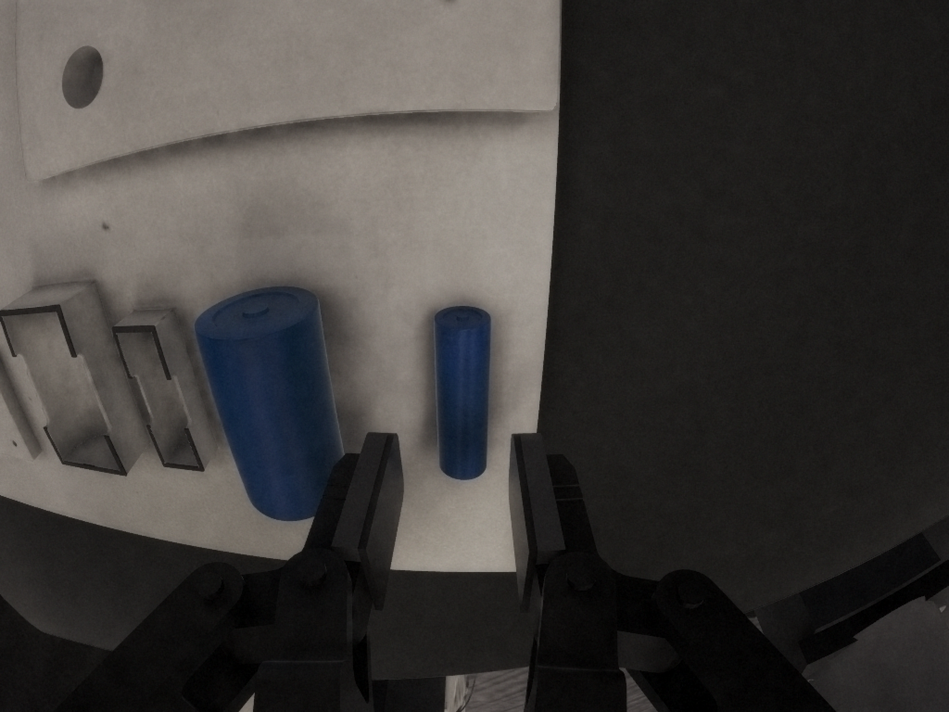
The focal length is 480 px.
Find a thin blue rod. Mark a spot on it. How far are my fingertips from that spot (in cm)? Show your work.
Where the fingertips would meet: pixel (454, 479), depth ≈ 11.1 cm
Thin blue rod: pixel (462, 457), depth ≈ 13.3 cm
Forward = object depth - fingertip depth = 13.3 - 11.1 = 2.2 cm
Right of the fingertips ≈ 0.2 cm
Down from the fingertips ≈ -0.1 cm
Distance = sqrt(forward^2 + right^2 + down^2) = sqrt(2.2^2 + 0.2^2 + (-0.1)^2) = 2.2 cm
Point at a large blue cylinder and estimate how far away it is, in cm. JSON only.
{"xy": [263, 353], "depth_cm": 9.8}
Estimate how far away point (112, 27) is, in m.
0.073
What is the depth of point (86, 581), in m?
0.229
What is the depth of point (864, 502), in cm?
18.3
